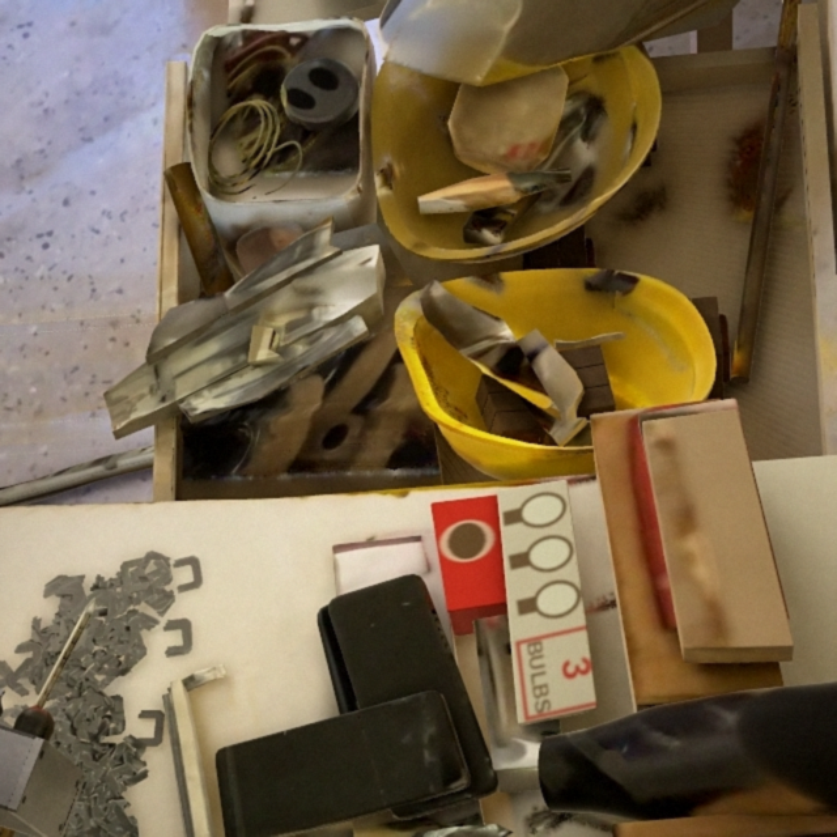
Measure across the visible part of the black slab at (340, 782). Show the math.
Actual span ≈ 7.0 cm
Opposite edges: (323, 719), (351, 820)
Span in pixels = √((351 − 323)² + (820 − 719)²) = 105 px
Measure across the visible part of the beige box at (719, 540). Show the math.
Actual span ≈ 6.5 cm
Opposite edges: (663, 551), (766, 532)
Span in pixels = √((766 − 663)² + (551 − 532)²) = 105 px
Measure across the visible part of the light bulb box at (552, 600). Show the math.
Actual span ≈ 4.9 cm
Opposite edges: (507, 607), (583, 597)
Span in pixels = √((583 − 507)² + (607 − 597)²) = 77 px
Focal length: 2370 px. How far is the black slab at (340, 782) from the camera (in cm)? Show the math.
Depth = focal length × actual span / span in pixels = 2370 × 7.0 / 105 = 158.0 cm
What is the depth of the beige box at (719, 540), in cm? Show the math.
Depth = focal length × actual span / span in pixels = 2370 × 6.5 / 105 = 146.7 cm
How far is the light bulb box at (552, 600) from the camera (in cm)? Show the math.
Depth = focal length × actual span / span in pixels = 2370 × 4.9 / 77 = 150.8 cm
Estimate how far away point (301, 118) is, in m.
1.950
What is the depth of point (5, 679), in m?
1.604
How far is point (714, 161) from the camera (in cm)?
201.0
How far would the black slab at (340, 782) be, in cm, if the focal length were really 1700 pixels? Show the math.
Depth = focal length × actual span / span in pixels = 1700 × 7.0 / 105 = 113.3 cm
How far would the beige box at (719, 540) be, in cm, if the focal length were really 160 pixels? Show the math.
Depth = focal length × actual span / span in pixels = 160 × 6.5 / 105 = 9.9 cm
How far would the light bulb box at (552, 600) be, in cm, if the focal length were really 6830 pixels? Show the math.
Depth = focal length × actual span / span in pixels = 6830 × 4.9 / 77 = 434.6 cm
